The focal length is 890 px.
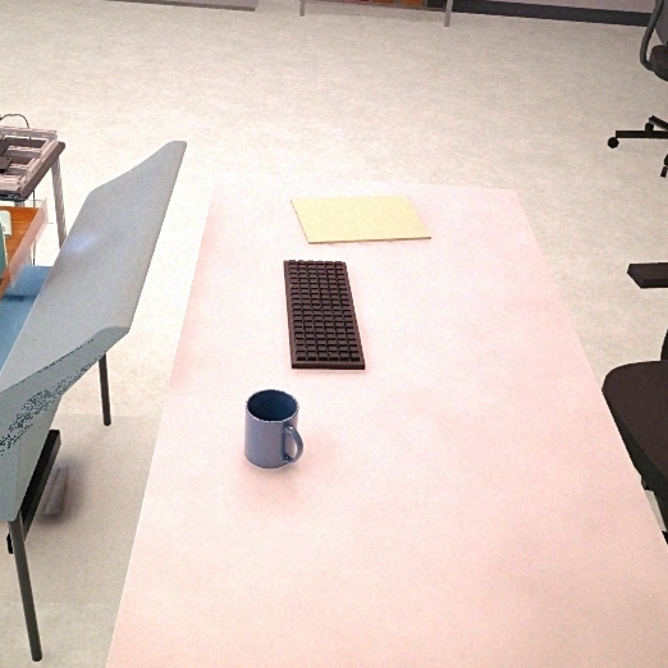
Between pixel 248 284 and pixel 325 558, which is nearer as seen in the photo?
pixel 325 558

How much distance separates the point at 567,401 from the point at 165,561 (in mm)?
741

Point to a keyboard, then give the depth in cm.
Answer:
[321,288], 174.6 cm

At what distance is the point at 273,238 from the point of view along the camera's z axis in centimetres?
193.8

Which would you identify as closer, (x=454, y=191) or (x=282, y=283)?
(x=282, y=283)

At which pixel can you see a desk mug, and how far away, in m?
[277,443], 1.311 m

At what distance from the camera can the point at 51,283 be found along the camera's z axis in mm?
1725

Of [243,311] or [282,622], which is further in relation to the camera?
[243,311]

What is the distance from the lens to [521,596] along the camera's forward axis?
118.4 centimetres

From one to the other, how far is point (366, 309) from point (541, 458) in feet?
1.584

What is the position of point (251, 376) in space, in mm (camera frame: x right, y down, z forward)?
(-141, 73, 1528)

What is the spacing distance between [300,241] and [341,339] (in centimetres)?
40.0

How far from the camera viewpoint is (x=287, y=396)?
4.420ft

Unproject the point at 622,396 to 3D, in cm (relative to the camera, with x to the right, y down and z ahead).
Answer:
(63.5, 13.6, 196.8)

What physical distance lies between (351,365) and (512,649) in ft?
1.930

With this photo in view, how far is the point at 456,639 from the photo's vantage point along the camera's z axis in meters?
1.122

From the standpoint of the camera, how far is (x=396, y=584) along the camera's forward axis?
1.185 meters

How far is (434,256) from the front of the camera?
1.928 meters

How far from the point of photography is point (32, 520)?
216.9 cm
